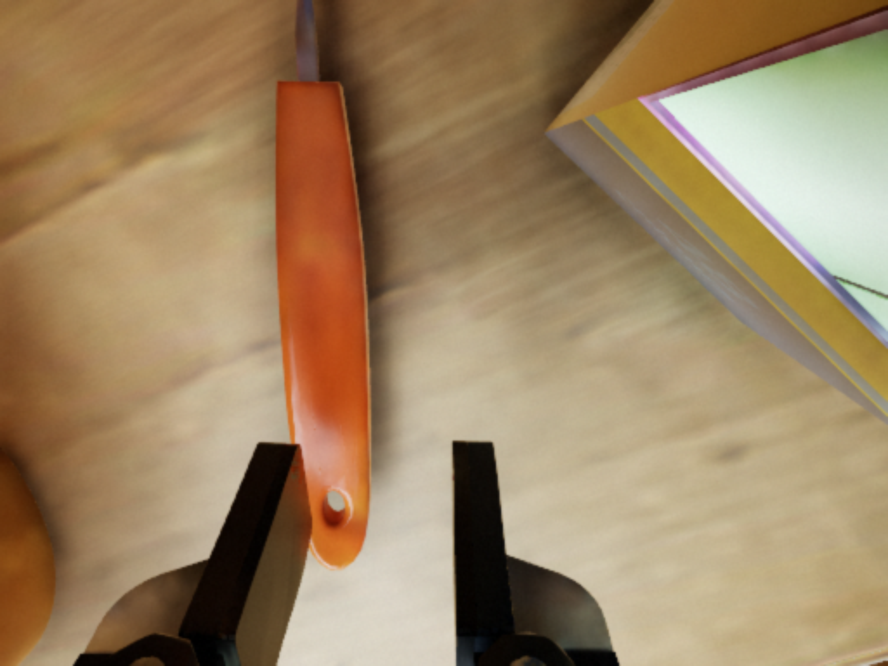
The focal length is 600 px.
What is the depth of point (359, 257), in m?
0.116
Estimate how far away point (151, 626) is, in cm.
7.7
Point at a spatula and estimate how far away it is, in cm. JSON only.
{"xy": [319, 396], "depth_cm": 12.2}
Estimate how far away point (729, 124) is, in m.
0.033
